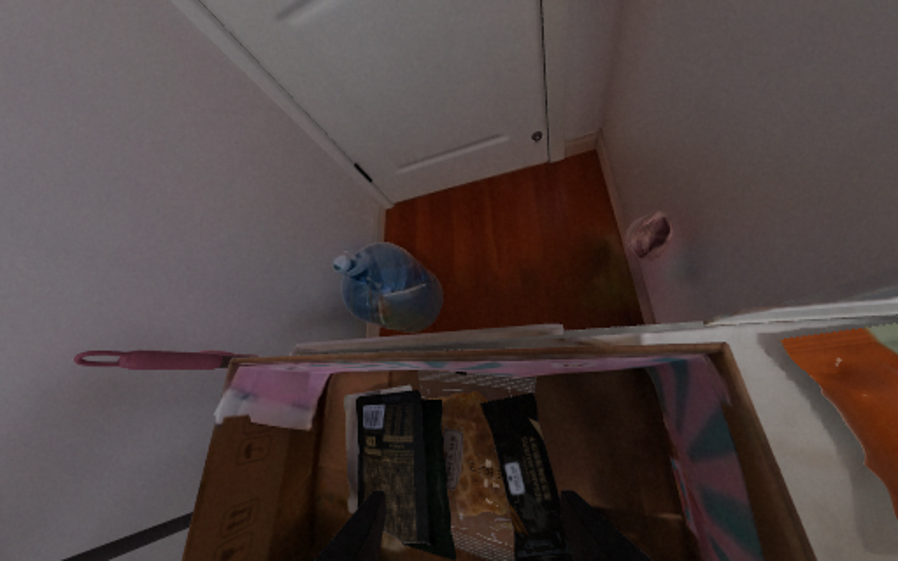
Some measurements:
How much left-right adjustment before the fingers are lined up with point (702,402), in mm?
111 mm right.

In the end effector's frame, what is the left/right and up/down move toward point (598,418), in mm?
105 mm right, 35 mm down.

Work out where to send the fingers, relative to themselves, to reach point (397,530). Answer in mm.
43 mm left, 100 mm down, 83 mm forward.

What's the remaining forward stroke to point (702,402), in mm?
35 mm.

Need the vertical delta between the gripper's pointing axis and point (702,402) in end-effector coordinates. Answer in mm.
17 mm up.

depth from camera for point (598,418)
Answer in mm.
201 mm.

